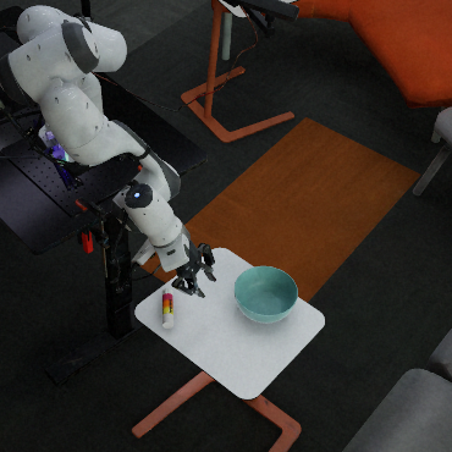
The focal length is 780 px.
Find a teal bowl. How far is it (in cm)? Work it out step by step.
Pixel: (273, 295)
Opposite edges: (234, 295), (297, 295)
Apparent span = 297 - 234 = 63 px
Real span ≈ 16.9 cm
Depth = focal length · real span / apparent span = 780 · 16.9 / 63 = 209.2 cm
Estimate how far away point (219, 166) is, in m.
3.41
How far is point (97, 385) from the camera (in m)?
2.67
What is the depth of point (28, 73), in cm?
158.0
